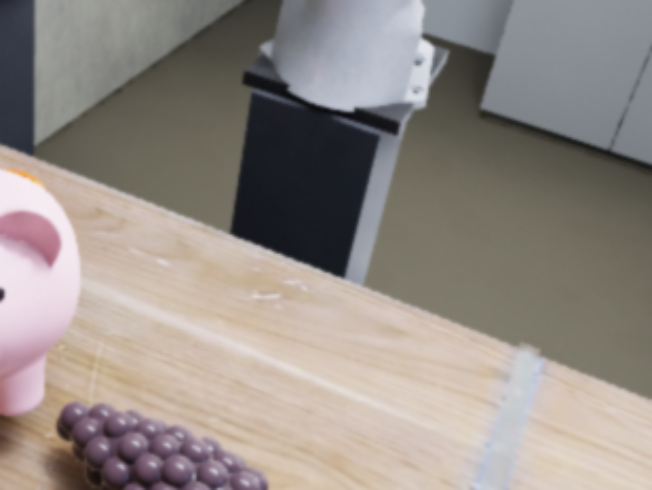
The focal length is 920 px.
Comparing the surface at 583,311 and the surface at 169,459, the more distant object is the surface at 583,311.
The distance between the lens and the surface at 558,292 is 2.224 metres.
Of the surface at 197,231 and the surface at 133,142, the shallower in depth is the surface at 197,231.
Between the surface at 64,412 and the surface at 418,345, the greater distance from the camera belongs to the surface at 418,345.
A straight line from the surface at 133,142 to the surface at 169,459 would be 2.016 metres long.
